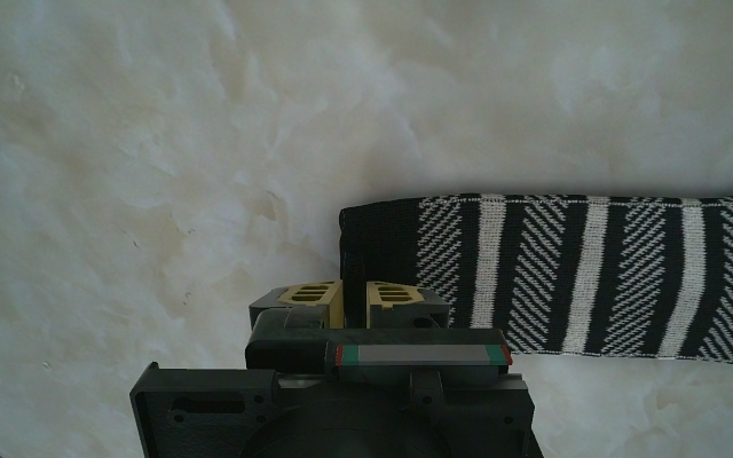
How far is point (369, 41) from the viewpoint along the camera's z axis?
182 mm

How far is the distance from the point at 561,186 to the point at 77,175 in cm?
22.4

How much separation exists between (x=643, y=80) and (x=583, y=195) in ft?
0.163

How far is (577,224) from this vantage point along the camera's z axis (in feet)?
0.647

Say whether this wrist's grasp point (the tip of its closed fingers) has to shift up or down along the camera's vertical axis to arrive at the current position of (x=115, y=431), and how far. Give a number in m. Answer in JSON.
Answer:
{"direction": "down", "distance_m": 0.097}

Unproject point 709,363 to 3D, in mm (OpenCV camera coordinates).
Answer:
(174, 68, 228)

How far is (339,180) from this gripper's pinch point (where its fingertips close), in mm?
51

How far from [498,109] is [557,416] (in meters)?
0.172

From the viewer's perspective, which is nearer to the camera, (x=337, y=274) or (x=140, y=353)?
(x=337, y=274)

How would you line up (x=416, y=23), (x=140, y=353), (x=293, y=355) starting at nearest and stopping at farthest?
(x=293, y=355) < (x=416, y=23) < (x=140, y=353)

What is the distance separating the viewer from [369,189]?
206mm

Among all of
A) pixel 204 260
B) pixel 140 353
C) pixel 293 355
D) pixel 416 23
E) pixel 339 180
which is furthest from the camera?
pixel 140 353

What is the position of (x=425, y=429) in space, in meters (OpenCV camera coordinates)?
(0.014, 0.049, 0.109)

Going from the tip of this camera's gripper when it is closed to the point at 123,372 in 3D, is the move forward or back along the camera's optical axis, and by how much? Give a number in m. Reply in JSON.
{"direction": "forward", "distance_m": 0.051}

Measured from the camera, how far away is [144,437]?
0.112m

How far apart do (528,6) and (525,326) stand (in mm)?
141

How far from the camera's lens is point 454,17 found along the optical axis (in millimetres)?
176

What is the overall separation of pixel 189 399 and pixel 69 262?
6.54 inches

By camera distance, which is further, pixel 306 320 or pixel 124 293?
pixel 124 293

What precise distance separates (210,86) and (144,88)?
0.029 m

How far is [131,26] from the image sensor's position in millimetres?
186

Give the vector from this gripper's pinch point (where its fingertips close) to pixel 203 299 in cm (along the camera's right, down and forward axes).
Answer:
(-8.0, 0.9, 2.7)

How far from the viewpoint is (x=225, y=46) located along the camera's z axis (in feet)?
0.612

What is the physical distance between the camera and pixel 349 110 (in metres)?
0.193

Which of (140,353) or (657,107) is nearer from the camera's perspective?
(657,107)

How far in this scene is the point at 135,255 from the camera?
22.9 cm

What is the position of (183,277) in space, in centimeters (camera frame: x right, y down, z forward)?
(-9.4, 2.5, 23.2)
